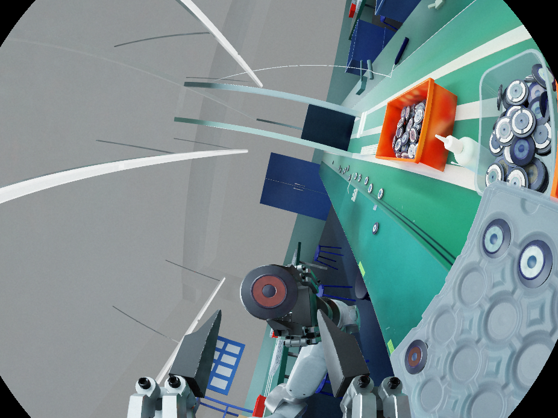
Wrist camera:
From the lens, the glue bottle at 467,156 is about 0.258 meters away.
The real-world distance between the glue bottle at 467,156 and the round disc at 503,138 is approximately 0.077 meters.
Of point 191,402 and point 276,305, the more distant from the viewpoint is point 276,305.
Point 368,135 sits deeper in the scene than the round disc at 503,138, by 0.999 meters.
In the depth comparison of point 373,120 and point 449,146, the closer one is point 449,146.
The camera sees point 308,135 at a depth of 1.782 meters.
